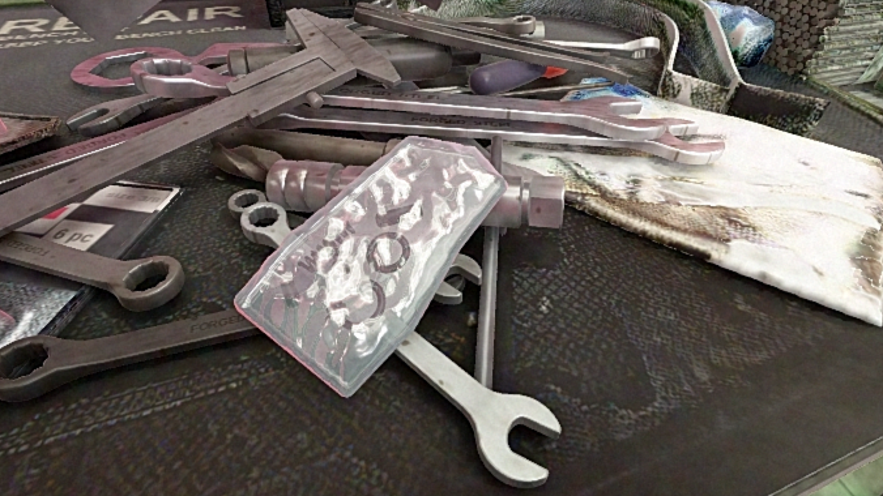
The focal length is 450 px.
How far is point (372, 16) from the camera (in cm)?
24.7
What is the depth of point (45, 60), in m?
0.296
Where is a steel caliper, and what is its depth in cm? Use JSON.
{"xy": [303, 77], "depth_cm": 21.3}
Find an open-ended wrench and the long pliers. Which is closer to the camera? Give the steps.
Open-ended wrench: pixel (576, 114), depth: about 21.8 cm
Long pliers: pixel (382, 18), depth: about 24.8 cm
Comparison: 21.8 < 24.8
Closer to the camera: open-ended wrench
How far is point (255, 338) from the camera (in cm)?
14.4
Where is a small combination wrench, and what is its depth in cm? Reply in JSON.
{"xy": [506, 413], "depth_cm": 11.9}
